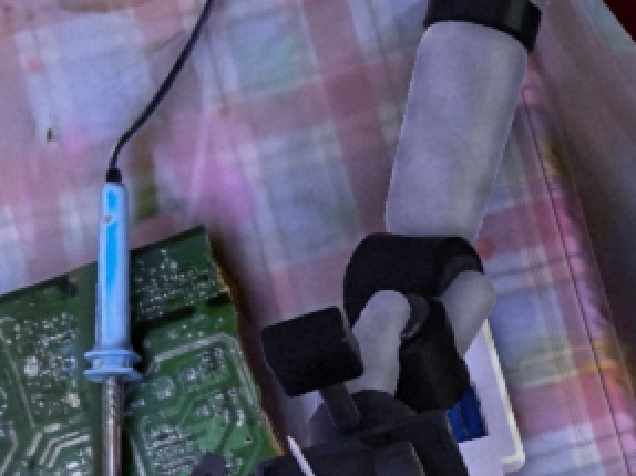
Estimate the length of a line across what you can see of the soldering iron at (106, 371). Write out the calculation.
Real size ≈ 3.1 cm
Opposite edges: (84, 371), (139, 371)
Size in the image = 139 − 84 = 55 px
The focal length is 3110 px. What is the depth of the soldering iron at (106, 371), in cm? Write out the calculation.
Distance = focal length × real size / size in the image = 3110 × 3.1 / 55 = 175.3 cm
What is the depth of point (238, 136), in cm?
189.0
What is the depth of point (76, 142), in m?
1.896
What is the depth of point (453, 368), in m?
1.646
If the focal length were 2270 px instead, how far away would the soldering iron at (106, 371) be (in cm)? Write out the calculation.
Distance = focal length × real size / size in the image = 2270 × 3.1 / 55 = 127.9 cm
